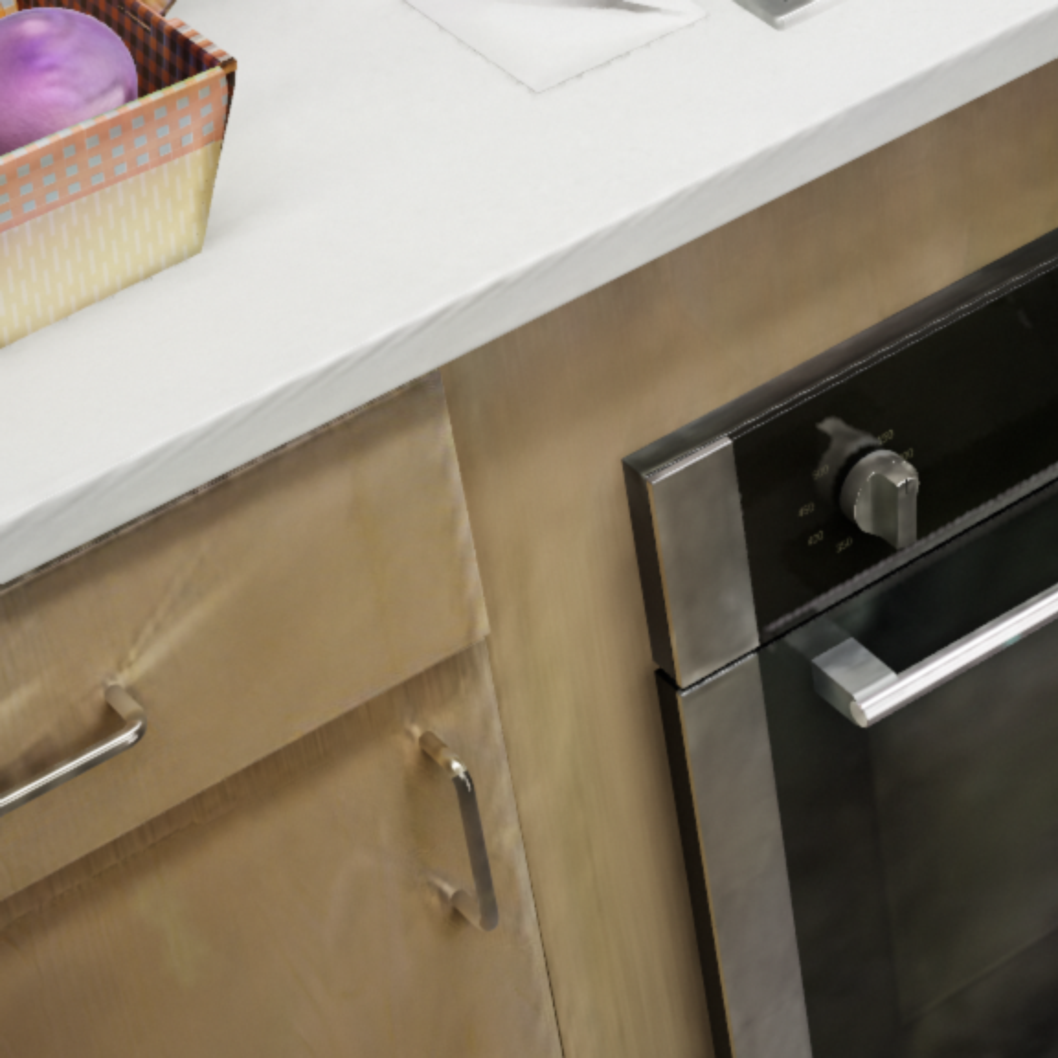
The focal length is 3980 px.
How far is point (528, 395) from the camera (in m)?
1.736
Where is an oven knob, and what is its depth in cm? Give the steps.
Pixel: (871, 480)
Edge pixels: (876, 535), (879, 448)
Apparent span = sqrt((879 - 876)**2 + (535 - 448)**2) = 87 px
Physical span ~ 4.1 cm
Distance = focal length * physical span / apparent span = 3980 * 4.1 / 87 = 187.6 cm
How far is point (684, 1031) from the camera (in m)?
2.016
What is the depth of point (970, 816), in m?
2.036
